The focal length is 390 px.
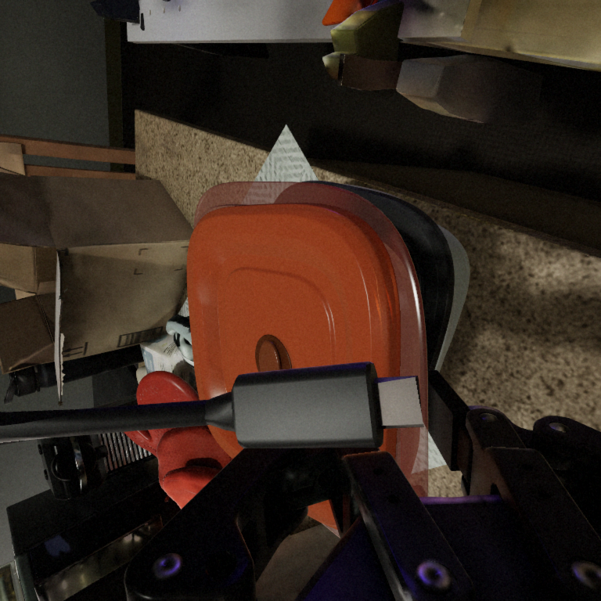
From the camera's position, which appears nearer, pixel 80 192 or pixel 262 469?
pixel 262 469

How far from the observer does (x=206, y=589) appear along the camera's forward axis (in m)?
0.067

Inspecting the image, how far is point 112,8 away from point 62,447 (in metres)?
0.652

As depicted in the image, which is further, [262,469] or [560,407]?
[560,407]

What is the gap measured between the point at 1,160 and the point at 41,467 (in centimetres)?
109.5

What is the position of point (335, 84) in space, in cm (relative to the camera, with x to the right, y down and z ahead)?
(12.7, -79.1, 142.8)

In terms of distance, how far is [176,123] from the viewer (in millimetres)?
592

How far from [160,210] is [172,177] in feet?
0.207

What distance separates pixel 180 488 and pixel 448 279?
0.455m

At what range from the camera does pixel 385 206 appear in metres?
0.232

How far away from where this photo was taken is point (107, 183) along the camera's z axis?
1.994 ft

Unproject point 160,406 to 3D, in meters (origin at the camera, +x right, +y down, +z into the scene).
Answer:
(-0.027, 0.020, 0.075)

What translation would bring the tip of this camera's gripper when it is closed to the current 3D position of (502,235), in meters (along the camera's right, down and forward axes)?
(0.105, -0.083, 0.106)

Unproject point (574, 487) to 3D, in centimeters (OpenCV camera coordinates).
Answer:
(7.8, 5.3, 11.2)

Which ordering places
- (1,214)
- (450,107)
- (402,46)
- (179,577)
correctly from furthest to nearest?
(402,46), (1,214), (450,107), (179,577)

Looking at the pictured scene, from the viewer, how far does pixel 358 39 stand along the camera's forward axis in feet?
0.753

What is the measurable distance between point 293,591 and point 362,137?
1.367 m

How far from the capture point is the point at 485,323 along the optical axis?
0.958 ft

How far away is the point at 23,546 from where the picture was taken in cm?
58.8

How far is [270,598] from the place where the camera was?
1.003 ft

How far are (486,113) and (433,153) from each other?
98.3 cm

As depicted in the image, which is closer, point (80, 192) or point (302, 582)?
point (302, 582)

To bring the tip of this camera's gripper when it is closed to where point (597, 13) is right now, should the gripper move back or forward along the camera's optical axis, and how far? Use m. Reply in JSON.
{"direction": "forward", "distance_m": 0.019}

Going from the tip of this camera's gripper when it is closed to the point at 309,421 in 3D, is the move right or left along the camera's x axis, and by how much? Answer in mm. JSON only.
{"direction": "left", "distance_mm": 34}

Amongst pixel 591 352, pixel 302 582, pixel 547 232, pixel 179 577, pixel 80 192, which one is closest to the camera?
pixel 179 577

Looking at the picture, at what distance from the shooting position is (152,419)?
0.074m

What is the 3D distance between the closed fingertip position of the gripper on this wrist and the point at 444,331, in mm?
77
